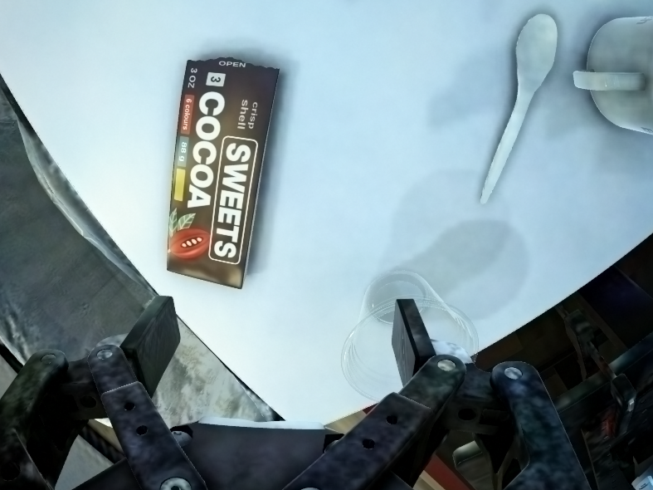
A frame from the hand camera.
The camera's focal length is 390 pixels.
Weighing the white plastic spoon at (538, 42) against the surface at (53, 330) for camera distance, the nearer is the white plastic spoon at (538, 42).
Of the brown candy box at (242, 107) and the surface at (308, 375), nearest the camera position is the brown candy box at (242, 107).
The distance from the brown candy box at (242, 107) to the surface at (35, 75) is 20.2 cm.
Seen from the camera, the surface at (353, 131) lies further off than the surface at (442, 365) by about 16.4 cm.
